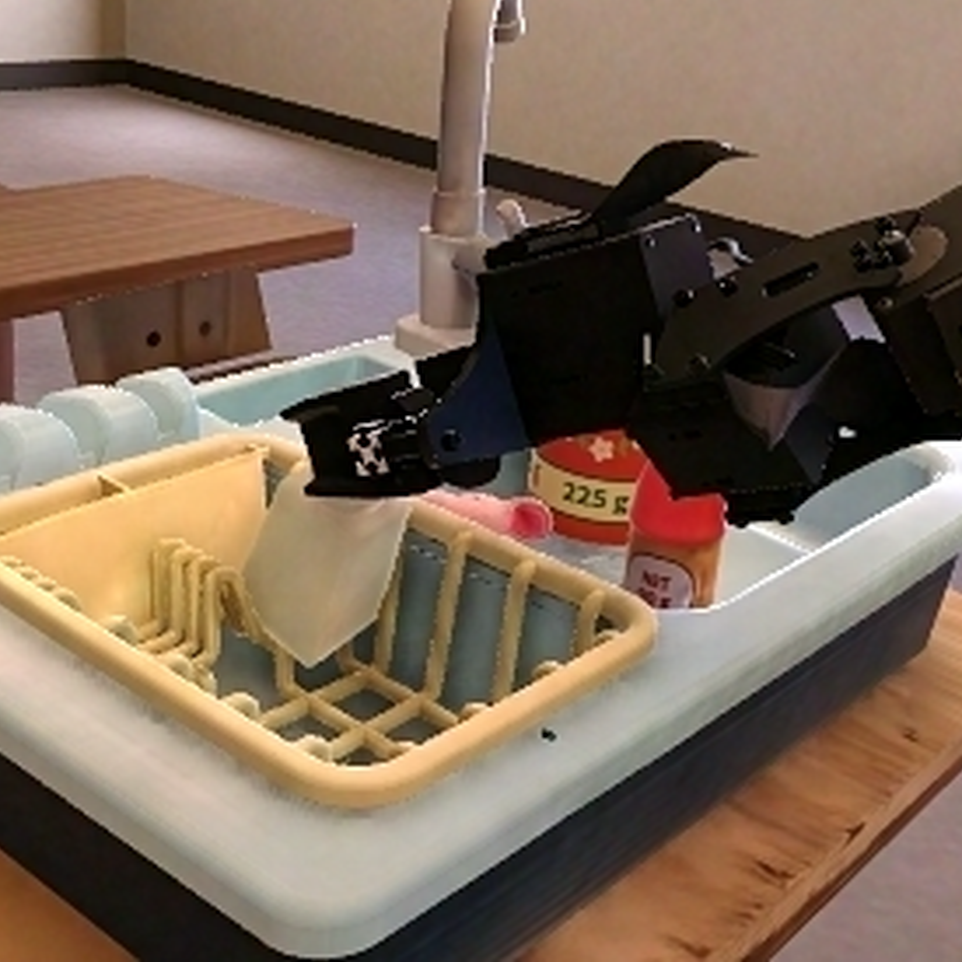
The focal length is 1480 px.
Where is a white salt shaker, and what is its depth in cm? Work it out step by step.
Pixel: (302, 592)
Edge pixels: (252, 546), (384, 590)
Size in pixels = √((384 − 252)² + (590 − 546)²) = 139 px
True size ≈ 4.4 cm
Depth = focal length × true size ÷ size in pixels = 1480 × 4.4 ÷ 139 = 46.8 cm
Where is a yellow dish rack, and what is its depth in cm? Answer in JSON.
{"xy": [36, 543], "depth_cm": 43.6}
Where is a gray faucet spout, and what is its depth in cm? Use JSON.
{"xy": [470, 33], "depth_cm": 59.1}
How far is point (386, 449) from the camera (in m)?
0.363
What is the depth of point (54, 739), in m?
0.349
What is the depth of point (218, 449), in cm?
50.4
